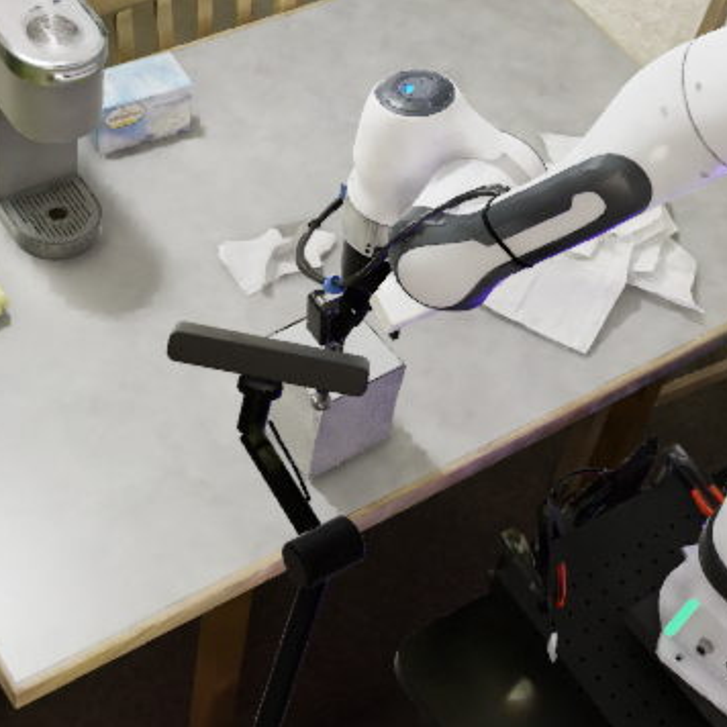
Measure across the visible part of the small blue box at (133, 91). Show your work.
True size ≈ 10.2 cm
Opposite edges: (126, 63), (148, 142)
Size in the image = √((148 - 126)² + (142 - 63)²) = 82 px
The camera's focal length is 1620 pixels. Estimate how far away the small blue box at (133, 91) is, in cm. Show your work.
Distance = focal length · true size / size in the image = 1620 · 10.2 / 82 = 201.5 cm
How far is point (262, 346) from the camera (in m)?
1.388
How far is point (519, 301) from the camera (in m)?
1.973
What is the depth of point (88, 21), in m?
1.748
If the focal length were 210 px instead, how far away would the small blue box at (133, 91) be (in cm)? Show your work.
Distance = focal length · true size / size in the image = 210 · 10.2 / 82 = 26.1 cm
